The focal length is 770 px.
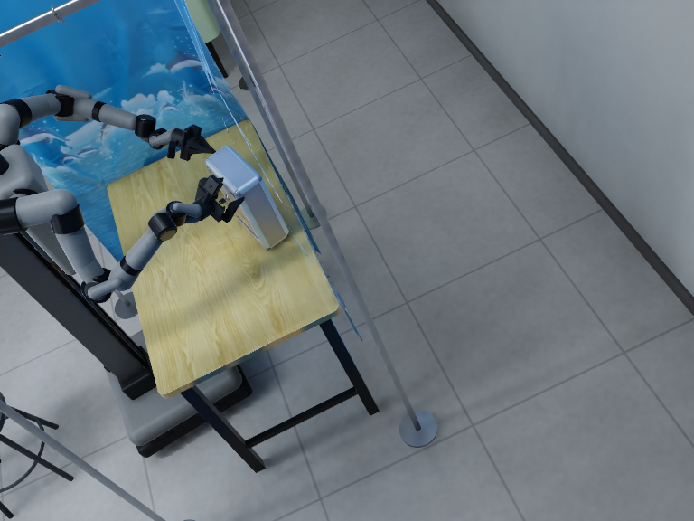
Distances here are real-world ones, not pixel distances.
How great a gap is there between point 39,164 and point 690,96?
2.134 metres

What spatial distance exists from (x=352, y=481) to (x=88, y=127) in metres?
1.555

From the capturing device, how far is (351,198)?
11.662 ft

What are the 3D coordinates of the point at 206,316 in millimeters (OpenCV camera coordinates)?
(-437, 173, 2407)

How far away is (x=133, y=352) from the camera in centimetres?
284.4

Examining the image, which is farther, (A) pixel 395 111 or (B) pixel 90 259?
(A) pixel 395 111

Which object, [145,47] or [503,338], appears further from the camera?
[503,338]

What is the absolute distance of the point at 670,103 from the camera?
228.3 centimetres

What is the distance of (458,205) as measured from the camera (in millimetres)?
3364

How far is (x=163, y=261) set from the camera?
8.511 ft

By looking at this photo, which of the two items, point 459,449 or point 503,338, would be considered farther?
point 503,338

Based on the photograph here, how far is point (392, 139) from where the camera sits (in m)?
3.709

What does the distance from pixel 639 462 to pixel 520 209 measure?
1163mm

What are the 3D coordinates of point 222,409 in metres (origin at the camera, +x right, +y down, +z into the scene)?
(-0.477, 0.571, 2.977)

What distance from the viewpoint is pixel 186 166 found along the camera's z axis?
112.10 inches

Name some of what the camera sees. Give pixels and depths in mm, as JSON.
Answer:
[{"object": "silver box", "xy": [266, 217], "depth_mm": 2400}]

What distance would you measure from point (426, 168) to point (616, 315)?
1119 mm

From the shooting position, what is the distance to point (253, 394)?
10.084ft
